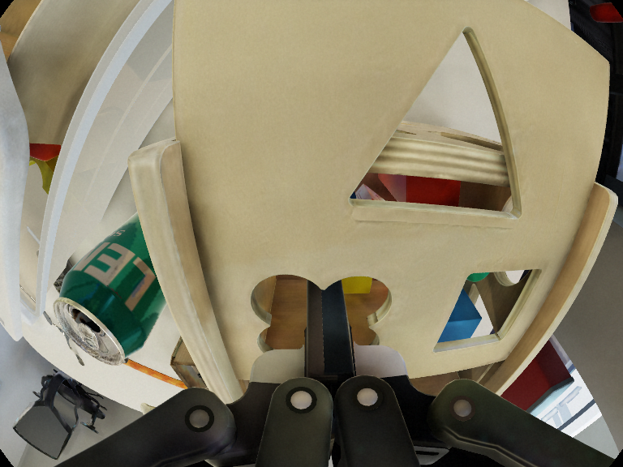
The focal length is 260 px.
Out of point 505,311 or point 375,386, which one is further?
point 505,311

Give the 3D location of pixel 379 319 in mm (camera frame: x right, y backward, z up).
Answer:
(20, -73, -25)

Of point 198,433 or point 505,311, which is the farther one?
point 505,311

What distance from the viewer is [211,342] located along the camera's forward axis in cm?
6.6

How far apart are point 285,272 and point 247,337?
1.17 inches

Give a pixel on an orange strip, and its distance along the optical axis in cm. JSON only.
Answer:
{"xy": [178, 382], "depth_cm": 33.2}

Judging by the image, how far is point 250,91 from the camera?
4.4cm

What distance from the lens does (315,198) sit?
0.179 ft

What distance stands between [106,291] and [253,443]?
0.382 ft

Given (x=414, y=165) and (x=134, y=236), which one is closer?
(x=414, y=165)

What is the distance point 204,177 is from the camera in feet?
0.171

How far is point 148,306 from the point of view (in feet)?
0.413

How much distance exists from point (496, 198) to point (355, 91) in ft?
0.348

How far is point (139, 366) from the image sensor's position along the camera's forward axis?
1.051 ft

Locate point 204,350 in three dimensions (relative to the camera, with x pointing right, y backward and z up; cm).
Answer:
(-3.1, -6.5, -3.3)

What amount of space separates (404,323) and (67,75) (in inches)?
7.32

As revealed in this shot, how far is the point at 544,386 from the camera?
926 millimetres

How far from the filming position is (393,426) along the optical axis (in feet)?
0.115
